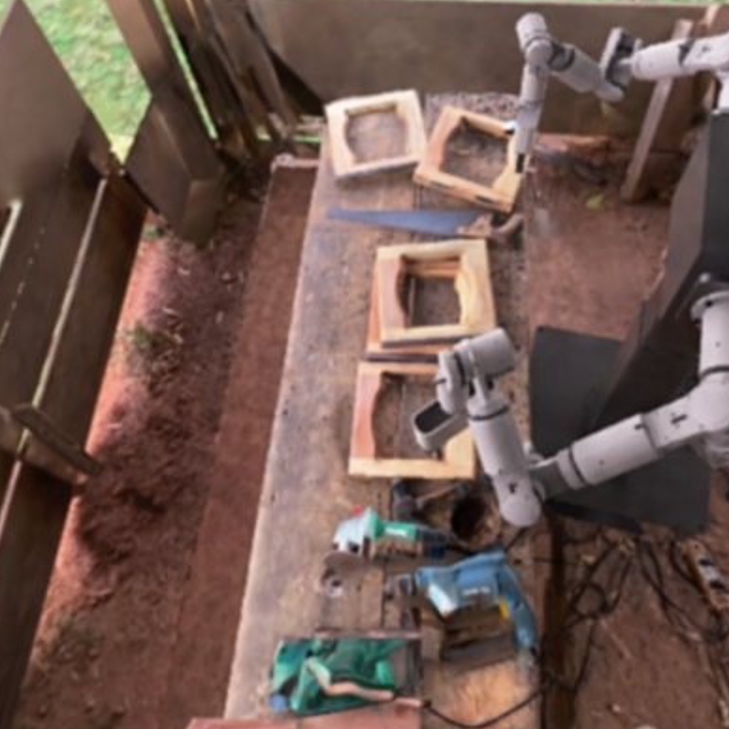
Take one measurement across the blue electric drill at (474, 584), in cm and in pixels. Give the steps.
Physical size ≈ 13.6 cm
Opposite edges: (462, 613), (489, 552)
Apparent size = √((489 - 462)² + (613 - 552)²) = 67 px
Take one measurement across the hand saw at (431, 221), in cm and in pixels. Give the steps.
Physical size ≈ 54.0 cm
Opposite edges: (327, 209), (517, 231)
Apparent size = √((517 - 327)² + (231 - 209)²) = 191 px
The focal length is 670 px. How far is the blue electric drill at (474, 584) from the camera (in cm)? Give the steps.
Depth = focal length × physical size / apparent size = 670 × 13.6 / 67 = 136.0 cm
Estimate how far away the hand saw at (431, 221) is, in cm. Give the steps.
Depth = focal length × physical size / apparent size = 670 × 54.0 / 191 = 189.4 cm
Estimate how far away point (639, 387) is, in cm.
167.9
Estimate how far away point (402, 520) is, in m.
1.494
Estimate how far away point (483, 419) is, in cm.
103.9
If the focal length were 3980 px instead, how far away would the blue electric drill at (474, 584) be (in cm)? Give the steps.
Depth = focal length × physical size / apparent size = 3980 × 13.6 / 67 = 807.9 cm
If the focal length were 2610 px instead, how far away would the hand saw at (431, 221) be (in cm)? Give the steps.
Depth = focal length × physical size / apparent size = 2610 × 54.0 / 191 = 737.9 cm
